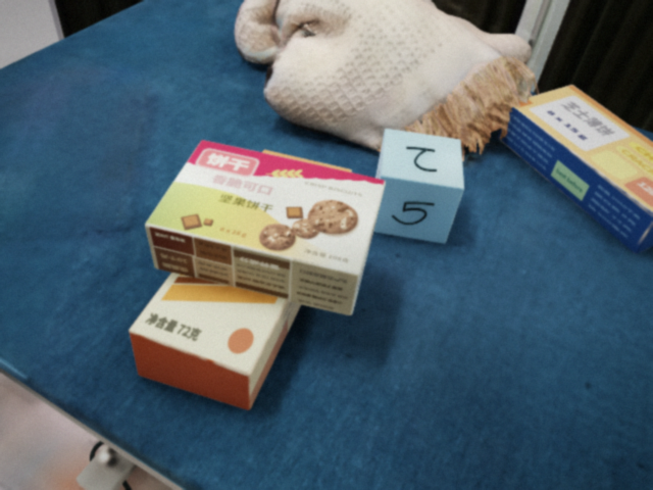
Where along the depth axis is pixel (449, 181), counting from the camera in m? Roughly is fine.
0.48

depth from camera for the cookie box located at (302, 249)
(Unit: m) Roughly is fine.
0.38

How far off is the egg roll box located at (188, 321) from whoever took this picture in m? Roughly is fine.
0.39

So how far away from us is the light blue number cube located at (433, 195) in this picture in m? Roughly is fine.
0.49

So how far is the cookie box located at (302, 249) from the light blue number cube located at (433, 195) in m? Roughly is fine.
0.16

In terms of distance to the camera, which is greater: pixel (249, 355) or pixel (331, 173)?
pixel (331, 173)

